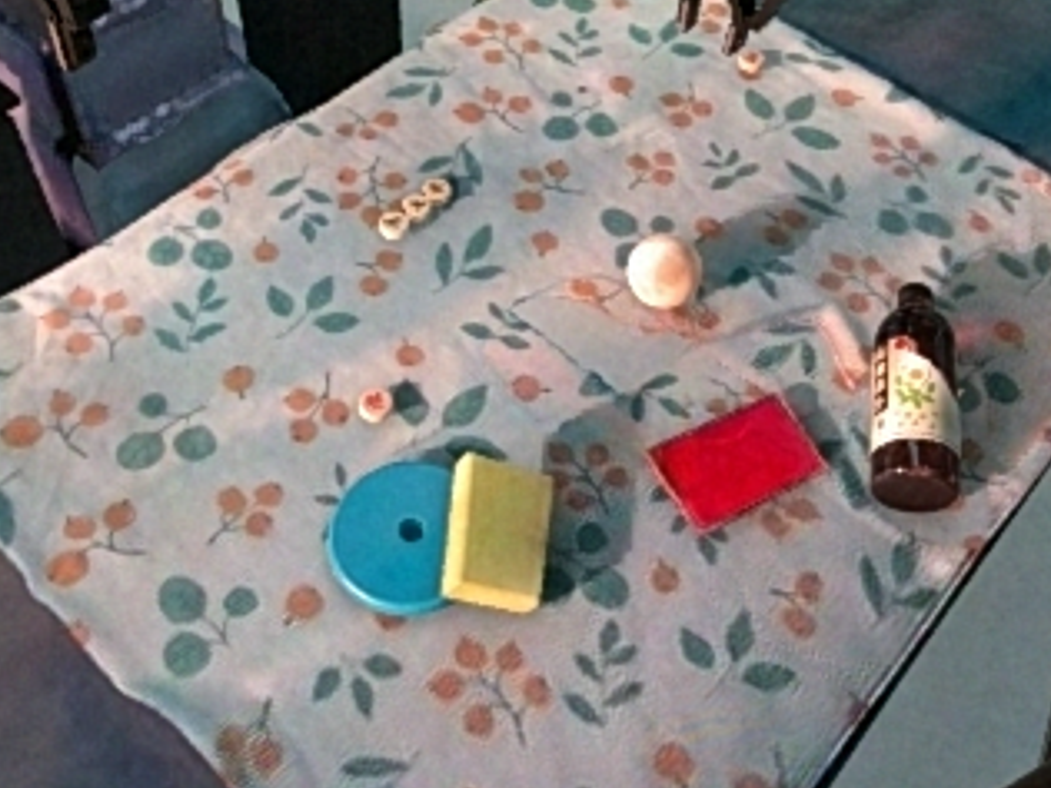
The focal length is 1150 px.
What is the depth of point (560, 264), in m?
0.998
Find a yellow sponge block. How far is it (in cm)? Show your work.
Position in the image: (507, 556)
Edge pixels: (487, 608), (505, 462)
Apparent size = sqrt((505 - 487)**2 + (608 - 462)**2) = 147 px
Physical size ~ 10.1 cm
Depth = focal length * physical size / apparent size = 1150 * 10.1 / 147 = 79.0 cm
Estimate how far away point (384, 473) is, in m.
0.844
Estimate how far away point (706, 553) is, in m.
0.839
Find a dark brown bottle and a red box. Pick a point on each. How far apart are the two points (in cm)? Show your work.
Dark brown bottle: pixel (922, 370), depth ~ 87.9 cm
Red box: pixel (736, 443), depth ~ 88.6 cm
Difference across the image ~ 15.2 cm
Depth difference = 88.6 - 87.9 = 0.7 cm
Straight-line distance = sqrt(difference across the image**2 + depth difference**2) = sqrt(15.2**2 + 0.7**2) = 15.2 cm
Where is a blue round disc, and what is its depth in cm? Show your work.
Position in the image: (394, 507)
Edge pixels: (389, 462), (393, 614)
Apparent size = sqrt((393 - 389)**2 + (614 - 462)**2) = 152 px
Physical size ~ 11.3 cm
Depth = focal length * physical size / apparent size = 1150 * 11.3 / 152 = 85.5 cm
